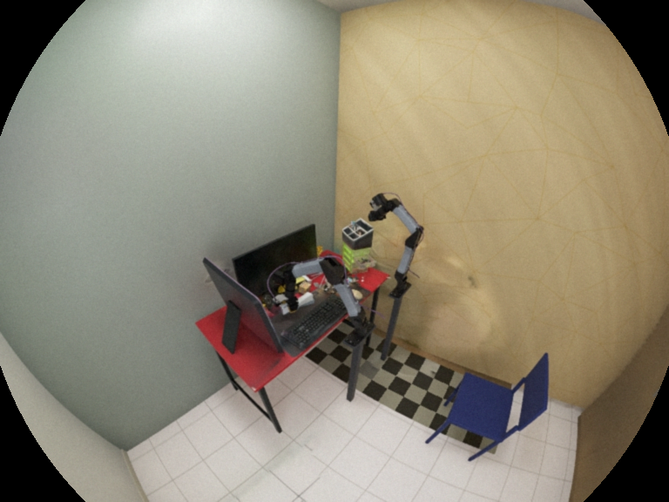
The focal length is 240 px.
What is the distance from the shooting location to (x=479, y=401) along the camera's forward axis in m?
1.10

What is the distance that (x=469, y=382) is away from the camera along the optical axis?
1.24 m

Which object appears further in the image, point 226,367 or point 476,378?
point 226,367

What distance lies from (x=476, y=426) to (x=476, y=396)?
0.22 m

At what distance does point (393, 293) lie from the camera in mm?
1549

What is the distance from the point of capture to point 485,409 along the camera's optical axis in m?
1.04

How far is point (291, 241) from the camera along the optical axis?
1.45 metres

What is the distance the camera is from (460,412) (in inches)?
41.70

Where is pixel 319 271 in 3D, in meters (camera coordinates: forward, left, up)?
(1.128, 0.071, -0.095)

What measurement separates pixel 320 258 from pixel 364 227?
707mm

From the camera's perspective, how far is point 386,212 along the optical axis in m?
1.44

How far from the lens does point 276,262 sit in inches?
55.05

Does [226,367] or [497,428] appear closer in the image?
[497,428]

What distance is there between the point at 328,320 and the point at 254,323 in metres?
0.42

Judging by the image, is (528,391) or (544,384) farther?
(528,391)

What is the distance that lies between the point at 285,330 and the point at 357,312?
0.40 m

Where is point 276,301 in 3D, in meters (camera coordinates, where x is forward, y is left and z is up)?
(1.213, 0.298, -0.258)
